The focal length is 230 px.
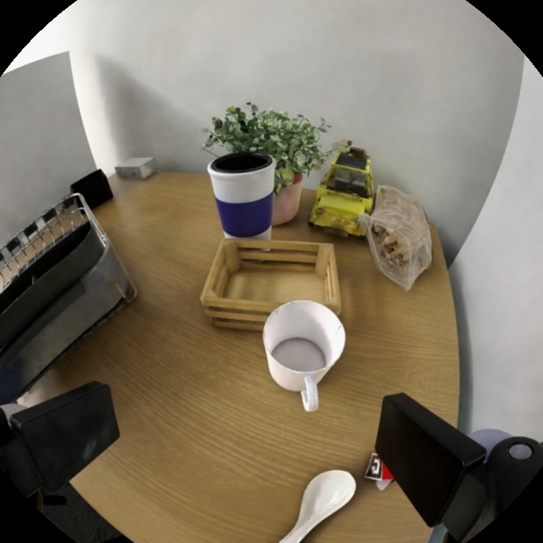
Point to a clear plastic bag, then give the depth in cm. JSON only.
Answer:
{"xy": [394, 244], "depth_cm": 28.0}

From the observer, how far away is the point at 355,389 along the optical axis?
0.229 m

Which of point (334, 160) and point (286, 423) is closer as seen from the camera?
point (286, 423)

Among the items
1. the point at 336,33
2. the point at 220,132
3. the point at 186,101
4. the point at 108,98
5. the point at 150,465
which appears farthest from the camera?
the point at 108,98

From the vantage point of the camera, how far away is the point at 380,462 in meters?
0.151

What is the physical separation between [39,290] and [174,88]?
687 mm

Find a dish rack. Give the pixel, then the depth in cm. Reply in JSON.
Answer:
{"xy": [73, 327], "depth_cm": 19.6}

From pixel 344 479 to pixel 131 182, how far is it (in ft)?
2.955

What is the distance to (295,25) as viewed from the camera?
0.995 feet

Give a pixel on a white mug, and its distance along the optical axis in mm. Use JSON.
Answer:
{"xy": [290, 364], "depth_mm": 246}

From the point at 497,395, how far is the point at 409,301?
0.215m

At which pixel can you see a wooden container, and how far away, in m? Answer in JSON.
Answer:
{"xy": [273, 289], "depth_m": 0.329}

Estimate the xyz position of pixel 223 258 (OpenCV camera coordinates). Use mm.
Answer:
(-68, -19, 323)

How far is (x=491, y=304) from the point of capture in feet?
0.876

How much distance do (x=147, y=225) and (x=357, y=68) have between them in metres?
0.594

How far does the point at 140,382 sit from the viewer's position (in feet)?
0.760

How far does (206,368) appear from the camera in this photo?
0.824ft

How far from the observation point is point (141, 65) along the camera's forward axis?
455 mm

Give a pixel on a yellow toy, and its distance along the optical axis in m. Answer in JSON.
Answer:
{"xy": [339, 190], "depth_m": 0.397}

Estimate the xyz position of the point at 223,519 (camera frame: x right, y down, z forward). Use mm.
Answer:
(-48, 247, 129)

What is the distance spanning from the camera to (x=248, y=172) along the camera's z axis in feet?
0.810

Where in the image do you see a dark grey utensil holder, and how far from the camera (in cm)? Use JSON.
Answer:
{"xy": [50, 291], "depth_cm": 16.2}

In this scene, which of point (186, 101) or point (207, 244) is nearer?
point (207, 244)
